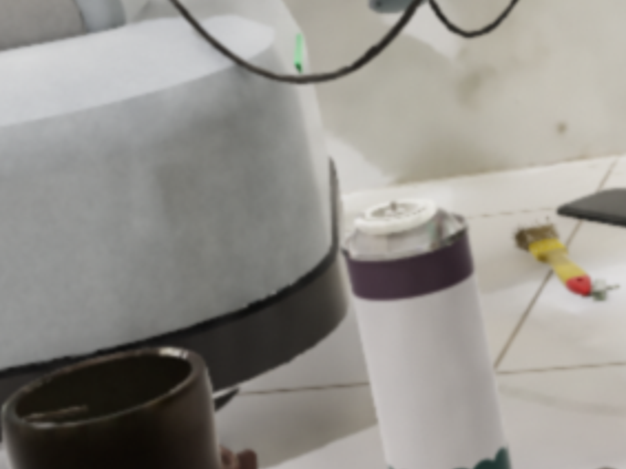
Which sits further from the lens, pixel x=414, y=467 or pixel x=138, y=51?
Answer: pixel x=138, y=51
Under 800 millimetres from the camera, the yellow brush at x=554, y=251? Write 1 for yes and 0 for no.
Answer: 0
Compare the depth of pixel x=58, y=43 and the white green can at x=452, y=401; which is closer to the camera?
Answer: the white green can at x=452, y=401
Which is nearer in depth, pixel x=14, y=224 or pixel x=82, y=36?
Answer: pixel x=14, y=224
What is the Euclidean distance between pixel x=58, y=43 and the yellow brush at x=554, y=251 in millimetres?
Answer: around 452 millimetres
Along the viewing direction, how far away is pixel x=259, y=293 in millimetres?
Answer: around 1062 millimetres
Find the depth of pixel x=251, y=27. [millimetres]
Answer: around 1164 millimetres
